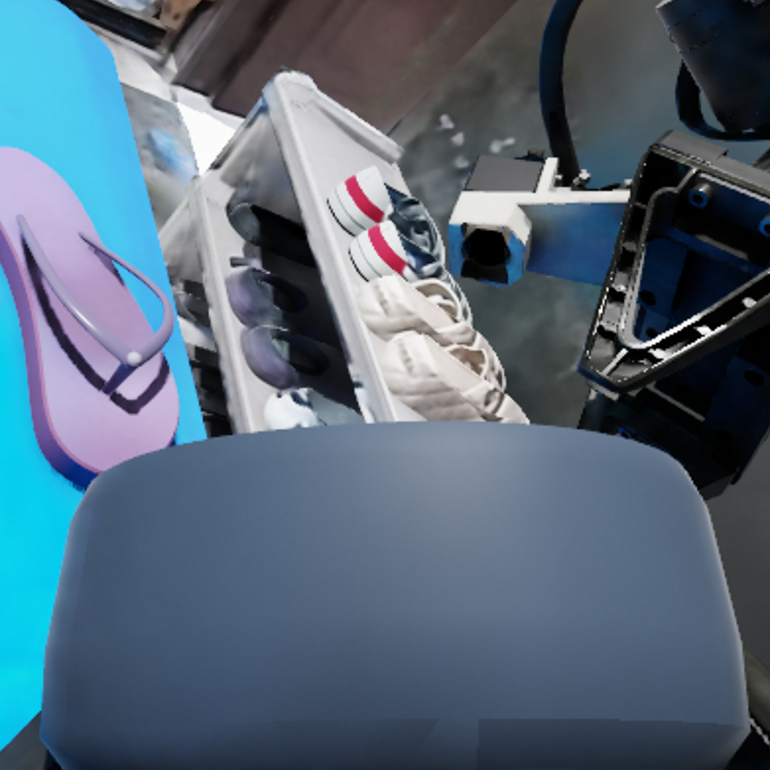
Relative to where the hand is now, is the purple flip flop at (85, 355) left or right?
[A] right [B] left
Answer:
B
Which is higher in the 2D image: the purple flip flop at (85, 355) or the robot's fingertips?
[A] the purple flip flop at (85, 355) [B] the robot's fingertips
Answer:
A
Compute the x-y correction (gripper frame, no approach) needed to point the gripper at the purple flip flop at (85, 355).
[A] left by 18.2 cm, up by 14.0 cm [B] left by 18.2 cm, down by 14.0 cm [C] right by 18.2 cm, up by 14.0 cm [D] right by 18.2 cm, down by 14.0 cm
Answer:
B
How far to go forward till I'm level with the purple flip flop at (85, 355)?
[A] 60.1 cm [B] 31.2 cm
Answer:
B
